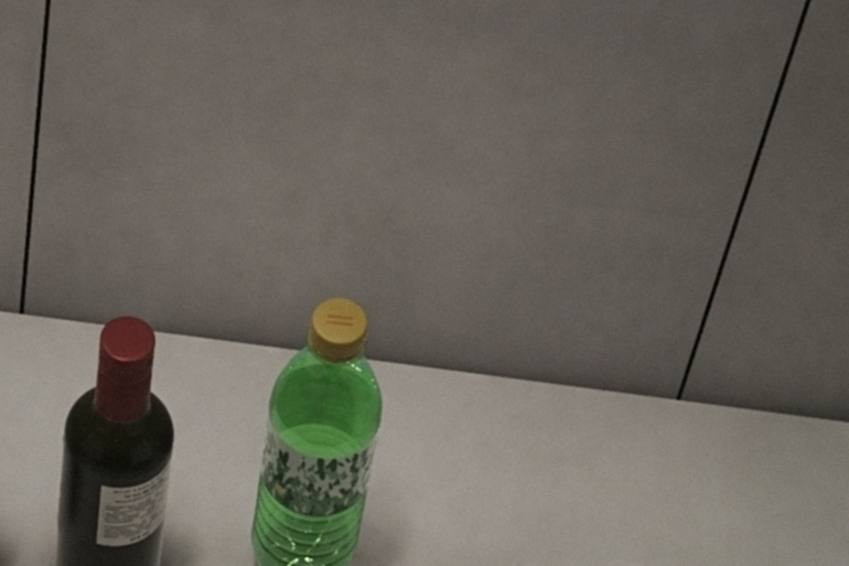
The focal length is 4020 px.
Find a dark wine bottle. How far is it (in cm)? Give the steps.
Pixel: (125, 530)
Edge pixels: (62, 439), (172, 446)
Size in pixels = √((172 − 62)² + (446 − 439)²) = 110 px
Actual size ≈ 6.0 cm
Depth = focal length × actual size / size in pixels = 4020 × 6.0 / 110 = 219.3 cm
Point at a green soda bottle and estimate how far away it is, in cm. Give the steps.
Pixel: (314, 530)
Edge pixels: (265, 427), (377, 442)
Size in pixels = √((377 − 265)² + (442 − 427)²) = 113 px
Actual size ≈ 6.2 cm
Depth = focal length × actual size / size in pixels = 4020 × 6.2 / 113 = 220.6 cm
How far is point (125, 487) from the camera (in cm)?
218.8
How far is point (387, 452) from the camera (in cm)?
238.1
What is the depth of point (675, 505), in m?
2.375
